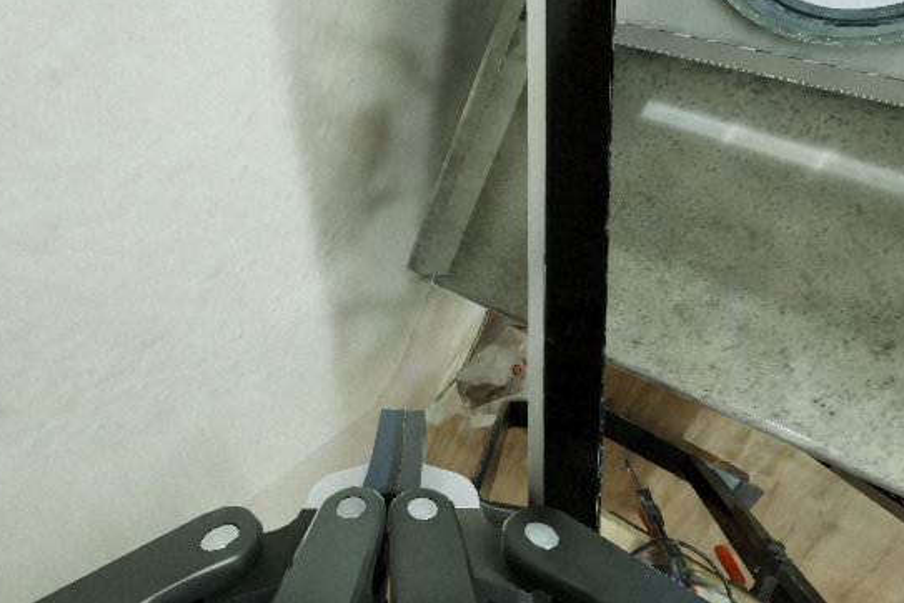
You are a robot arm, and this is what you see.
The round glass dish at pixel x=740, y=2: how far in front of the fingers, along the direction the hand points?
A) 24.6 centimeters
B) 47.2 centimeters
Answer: A) 24.6 centimeters
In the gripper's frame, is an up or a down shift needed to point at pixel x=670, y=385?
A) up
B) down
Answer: B) down
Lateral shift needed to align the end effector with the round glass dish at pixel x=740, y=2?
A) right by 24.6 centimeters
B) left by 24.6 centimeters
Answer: A) right by 24.6 centimeters
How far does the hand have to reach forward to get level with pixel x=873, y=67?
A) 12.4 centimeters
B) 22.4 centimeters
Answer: B) 22.4 centimeters
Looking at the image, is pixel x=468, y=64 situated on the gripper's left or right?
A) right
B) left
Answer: A) right
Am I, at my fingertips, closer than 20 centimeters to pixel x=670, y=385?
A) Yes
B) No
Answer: B) No
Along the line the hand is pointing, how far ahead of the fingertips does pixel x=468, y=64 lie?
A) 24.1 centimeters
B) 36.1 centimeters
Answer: A) 24.1 centimeters
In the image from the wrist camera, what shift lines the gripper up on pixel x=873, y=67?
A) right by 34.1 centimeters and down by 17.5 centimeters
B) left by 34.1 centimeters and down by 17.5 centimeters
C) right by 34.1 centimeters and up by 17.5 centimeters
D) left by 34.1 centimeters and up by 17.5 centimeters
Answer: C) right by 34.1 centimeters and up by 17.5 centimeters
